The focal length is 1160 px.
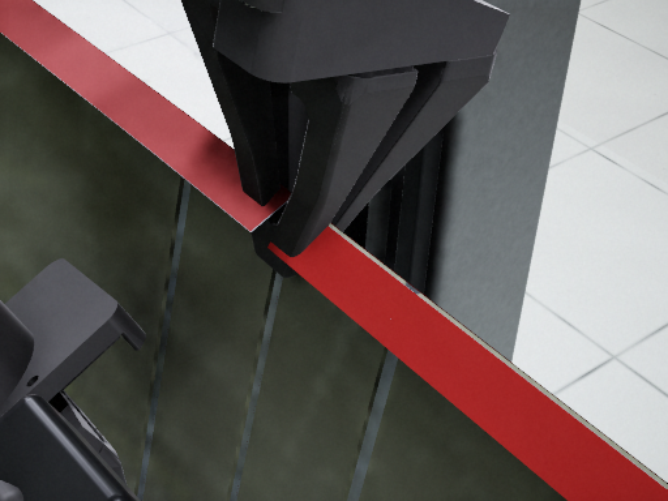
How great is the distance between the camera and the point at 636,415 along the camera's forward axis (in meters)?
1.59

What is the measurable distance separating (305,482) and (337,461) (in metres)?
0.02

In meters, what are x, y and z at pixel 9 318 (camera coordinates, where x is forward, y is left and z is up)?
(0.324, 0.091, -0.019)

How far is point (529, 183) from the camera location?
762mm

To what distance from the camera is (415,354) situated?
270 mm

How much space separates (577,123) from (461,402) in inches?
78.75

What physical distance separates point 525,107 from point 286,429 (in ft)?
1.42

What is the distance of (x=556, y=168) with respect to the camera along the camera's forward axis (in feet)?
6.78

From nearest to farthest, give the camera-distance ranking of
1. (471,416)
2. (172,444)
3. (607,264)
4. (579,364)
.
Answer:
(471,416) < (172,444) < (579,364) < (607,264)

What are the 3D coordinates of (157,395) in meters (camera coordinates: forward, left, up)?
(0.379, 0.058, -0.048)

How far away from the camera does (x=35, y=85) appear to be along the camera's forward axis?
39.3 centimetres

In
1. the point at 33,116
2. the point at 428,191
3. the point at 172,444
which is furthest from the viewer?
the point at 428,191

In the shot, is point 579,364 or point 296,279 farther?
point 579,364

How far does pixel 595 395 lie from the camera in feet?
5.30

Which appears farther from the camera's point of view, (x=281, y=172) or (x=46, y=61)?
(x=46, y=61)

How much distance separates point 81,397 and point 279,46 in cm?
22.7

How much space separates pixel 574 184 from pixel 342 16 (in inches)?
72.79

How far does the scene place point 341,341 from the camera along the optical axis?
11.73 inches

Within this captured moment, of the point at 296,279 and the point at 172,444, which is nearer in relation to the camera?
the point at 296,279

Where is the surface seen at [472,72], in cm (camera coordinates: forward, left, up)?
(26.6, -3.2, 4.1)

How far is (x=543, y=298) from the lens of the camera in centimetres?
178.1

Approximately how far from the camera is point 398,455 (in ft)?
0.95

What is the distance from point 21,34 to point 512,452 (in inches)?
8.59
